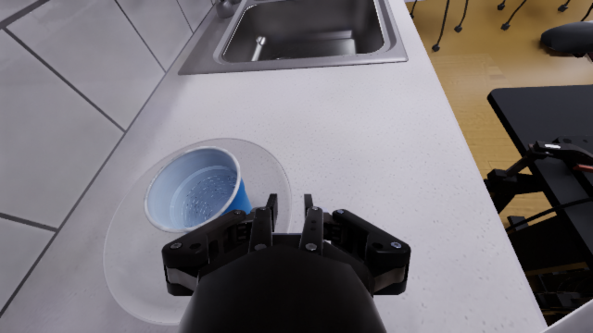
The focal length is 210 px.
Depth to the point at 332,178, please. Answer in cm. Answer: 32.3 centimetres
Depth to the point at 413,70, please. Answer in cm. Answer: 43.9 centimetres
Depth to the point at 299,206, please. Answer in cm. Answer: 30.4 centimetres
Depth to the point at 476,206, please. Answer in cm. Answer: 27.6 centimetres
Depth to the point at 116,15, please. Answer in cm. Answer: 41.3 centimetres
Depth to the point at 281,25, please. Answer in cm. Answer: 78.3 centimetres
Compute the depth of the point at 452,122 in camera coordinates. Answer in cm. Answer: 35.4 centimetres
